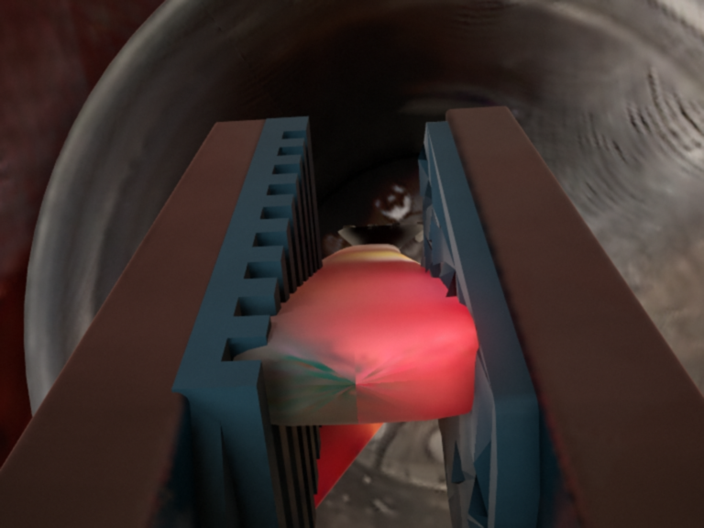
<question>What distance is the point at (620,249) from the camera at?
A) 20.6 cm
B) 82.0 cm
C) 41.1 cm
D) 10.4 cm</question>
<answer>A) 20.6 cm</answer>
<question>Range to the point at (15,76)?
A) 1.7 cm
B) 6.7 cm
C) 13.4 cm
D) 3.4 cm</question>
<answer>C) 13.4 cm</answer>
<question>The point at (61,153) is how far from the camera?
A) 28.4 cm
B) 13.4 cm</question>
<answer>B) 13.4 cm</answer>
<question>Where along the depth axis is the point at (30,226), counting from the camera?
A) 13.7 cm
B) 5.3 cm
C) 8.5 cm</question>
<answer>A) 13.7 cm</answer>
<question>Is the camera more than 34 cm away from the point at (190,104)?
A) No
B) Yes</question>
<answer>A) No</answer>
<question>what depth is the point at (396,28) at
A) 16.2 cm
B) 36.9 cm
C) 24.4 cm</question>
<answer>A) 16.2 cm</answer>
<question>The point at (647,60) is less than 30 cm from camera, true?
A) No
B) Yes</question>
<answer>B) Yes</answer>
